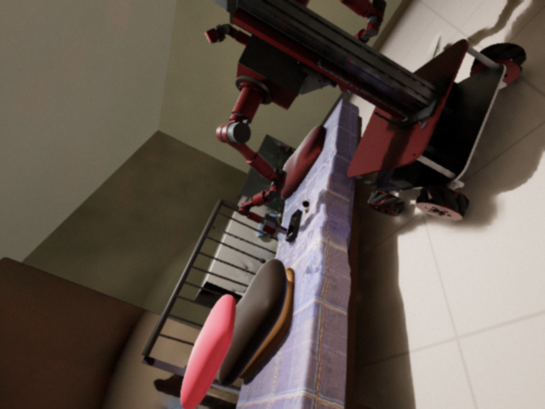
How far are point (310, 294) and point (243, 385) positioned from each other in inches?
26.21

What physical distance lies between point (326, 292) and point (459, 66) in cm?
97.9

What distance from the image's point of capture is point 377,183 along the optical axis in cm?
152.8

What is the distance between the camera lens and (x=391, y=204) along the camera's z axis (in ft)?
4.545

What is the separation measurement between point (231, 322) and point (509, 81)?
156.0 cm

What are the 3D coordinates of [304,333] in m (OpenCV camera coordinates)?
(0.119, 0.480, 1.004)

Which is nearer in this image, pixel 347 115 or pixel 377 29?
pixel 377 29

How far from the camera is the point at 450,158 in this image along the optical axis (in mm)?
1070

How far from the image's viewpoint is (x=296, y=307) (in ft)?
3.842

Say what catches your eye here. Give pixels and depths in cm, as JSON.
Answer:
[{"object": "black box", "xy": [299, 214], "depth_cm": 172.4}, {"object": "dark brown cushion", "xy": [253, 318], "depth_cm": 110.7}, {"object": "maroon cushion", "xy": [307, 147], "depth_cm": 188.1}, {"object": "pinkish-red pillow", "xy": [214, 345], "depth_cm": 107.4}]

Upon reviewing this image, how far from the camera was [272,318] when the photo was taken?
3.513 ft

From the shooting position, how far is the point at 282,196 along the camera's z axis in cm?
219.0

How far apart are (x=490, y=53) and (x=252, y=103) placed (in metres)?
0.983

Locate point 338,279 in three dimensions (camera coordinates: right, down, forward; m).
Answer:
(0.281, 0.317, 1.149)

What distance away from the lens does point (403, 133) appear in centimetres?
113.3

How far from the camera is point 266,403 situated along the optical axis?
1041 mm

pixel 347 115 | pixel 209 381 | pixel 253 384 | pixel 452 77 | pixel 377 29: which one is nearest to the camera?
pixel 452 77

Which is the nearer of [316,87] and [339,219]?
[316,87]
